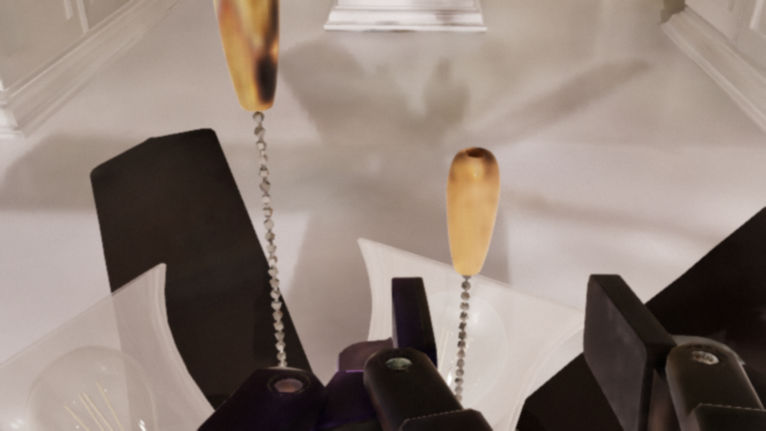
Is 20 centimeters more than the distance from the fingertips to the surface at (247,30)? Return a boolean.
Answer:
True
Relative to my gripper, is the surface at (582,376) on the left or the right?
Answer:
Right.
Does the ray from the fingers go within 5 centimeters of the surface at (462,316)? Return a boolean.
Answer:
True
The surface at (582,376): still ahead of the fingertips after they advance 50 centimeters in the direction they face? Return a boolean.
Answer:
False
